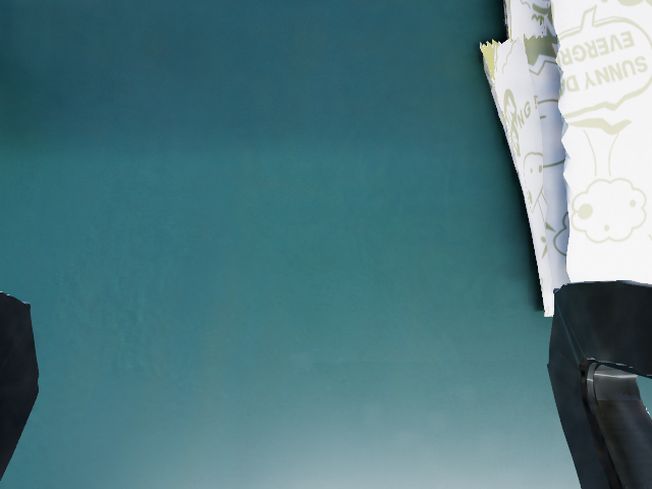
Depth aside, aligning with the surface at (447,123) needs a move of 64 mm to the right and 7 mm up.
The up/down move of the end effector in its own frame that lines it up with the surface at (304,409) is 112 mm down.
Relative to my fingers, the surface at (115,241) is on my left.
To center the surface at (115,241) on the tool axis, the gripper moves 91 mm to the left and 43 mm down.
